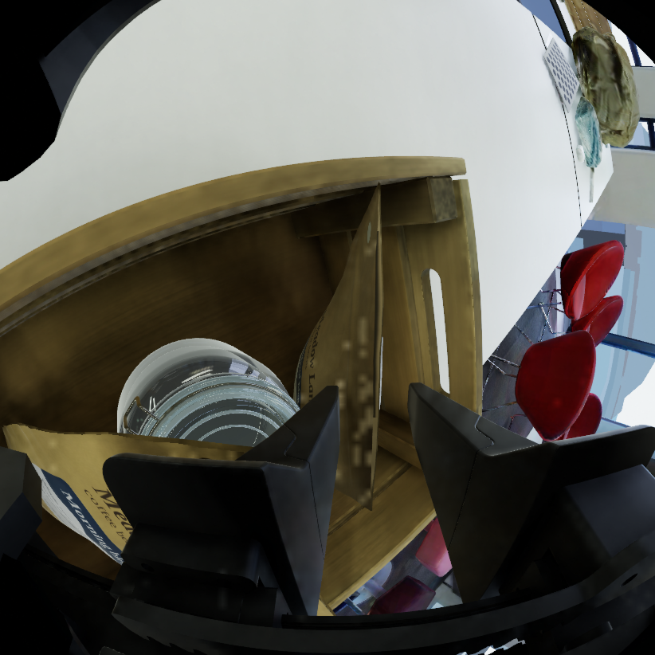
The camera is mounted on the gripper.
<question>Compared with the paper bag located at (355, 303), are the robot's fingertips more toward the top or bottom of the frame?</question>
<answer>Bottom</answer>
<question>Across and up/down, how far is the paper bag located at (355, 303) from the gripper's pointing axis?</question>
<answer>0.5 centimetres to the left / 2.7 centimetres up</answer>
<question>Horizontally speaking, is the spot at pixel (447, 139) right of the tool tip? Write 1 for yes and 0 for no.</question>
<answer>1</answer>
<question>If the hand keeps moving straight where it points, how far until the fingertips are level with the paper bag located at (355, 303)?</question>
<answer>Approximately 3.1 centimetres</answer>
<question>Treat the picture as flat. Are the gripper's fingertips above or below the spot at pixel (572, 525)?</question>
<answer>Above</answer>
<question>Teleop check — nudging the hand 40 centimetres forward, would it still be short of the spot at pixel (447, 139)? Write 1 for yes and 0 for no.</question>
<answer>0</answer>
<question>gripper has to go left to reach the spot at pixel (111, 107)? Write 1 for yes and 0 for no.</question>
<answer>1</answer>
